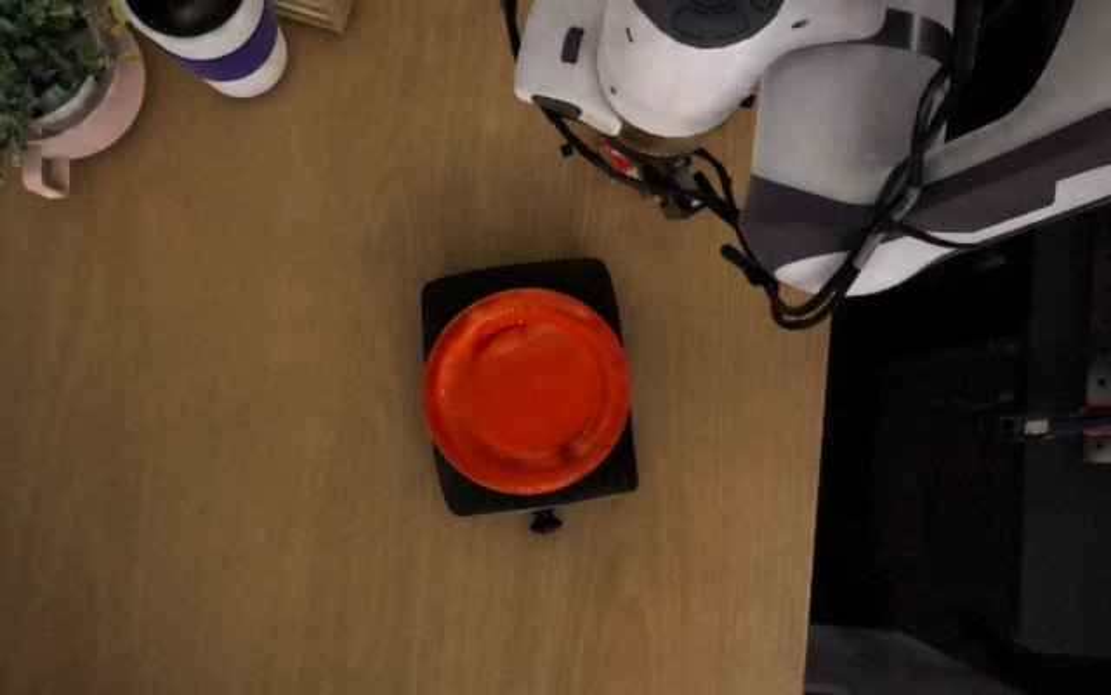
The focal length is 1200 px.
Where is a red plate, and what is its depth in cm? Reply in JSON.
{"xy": [495, 383], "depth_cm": 82.6}
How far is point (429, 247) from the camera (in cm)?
91.4
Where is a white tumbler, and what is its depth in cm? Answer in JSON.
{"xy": [238, 47], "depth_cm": 79.8}
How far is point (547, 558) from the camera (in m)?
0.90
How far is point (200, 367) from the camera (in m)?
0.90
